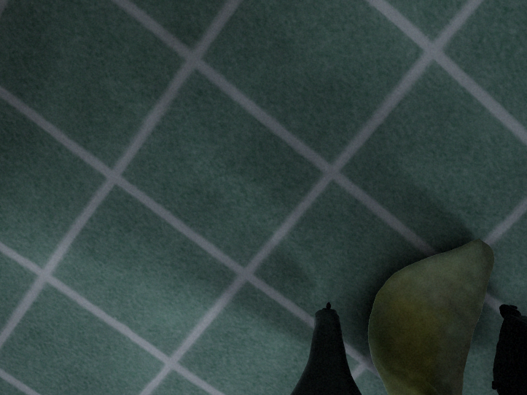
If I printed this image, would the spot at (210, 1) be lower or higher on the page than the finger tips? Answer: higher
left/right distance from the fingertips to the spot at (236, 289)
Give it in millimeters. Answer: left by 52
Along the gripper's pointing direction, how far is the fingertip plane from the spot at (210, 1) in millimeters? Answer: 11
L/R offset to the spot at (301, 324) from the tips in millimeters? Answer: left by 32
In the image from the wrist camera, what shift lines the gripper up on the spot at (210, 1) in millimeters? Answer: left by 58; up by 89
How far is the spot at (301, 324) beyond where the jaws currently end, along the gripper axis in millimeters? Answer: 6
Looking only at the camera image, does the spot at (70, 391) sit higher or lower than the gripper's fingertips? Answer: lower
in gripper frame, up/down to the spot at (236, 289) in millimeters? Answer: up by 10
